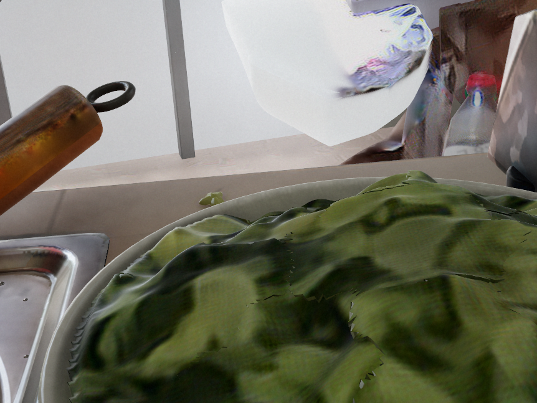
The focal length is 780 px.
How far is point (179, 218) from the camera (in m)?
0.393
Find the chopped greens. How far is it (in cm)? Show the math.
Position in the image: (331, 262)
Endpoints: (291, 251), (524, 225)
Apparent size = sqrt((524 - 291)^2 + (251 - 225)^2) = 234 px
Actual size ≈ 5.0 cm
Depth = focal length * actual size / apparent size = 780 * 5.0 / 234 = 16.7 cm
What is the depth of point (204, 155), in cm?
225.4
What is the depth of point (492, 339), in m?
0.132
